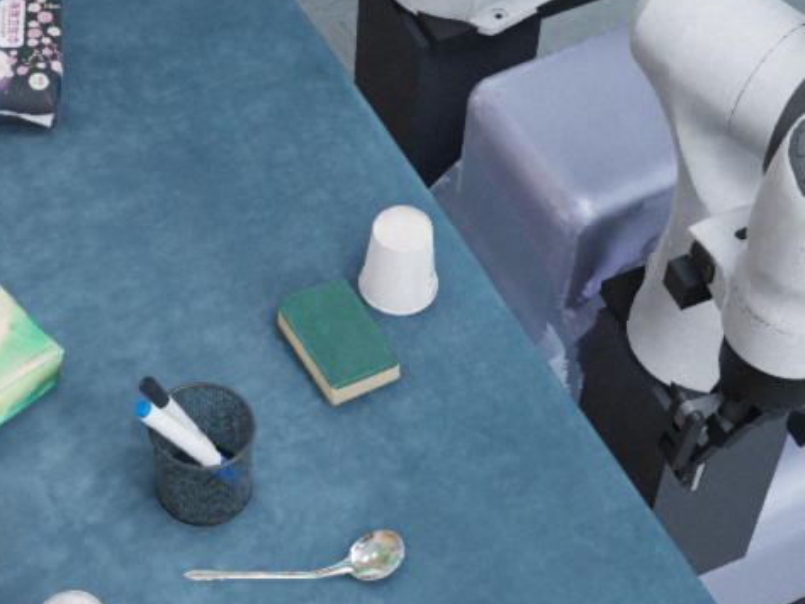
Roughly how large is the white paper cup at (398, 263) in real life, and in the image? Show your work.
True size ≈ 10.3 cm
Edge pixels: (398, 205), (398, 315)
Apparent size = 315 - 205 = 110 px
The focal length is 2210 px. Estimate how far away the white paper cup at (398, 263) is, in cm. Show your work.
Depth = focal length * true size / apparent size = 2210 * 10.3 / 110 = 206.9 cm
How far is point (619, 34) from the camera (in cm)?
219.1
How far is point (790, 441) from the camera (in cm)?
235.5
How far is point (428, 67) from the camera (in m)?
2.25
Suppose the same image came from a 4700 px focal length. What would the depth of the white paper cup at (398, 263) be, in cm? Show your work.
Depth = focal length * true size / apparent size = 4700 * 10.3 / 110 = 440.1 cm
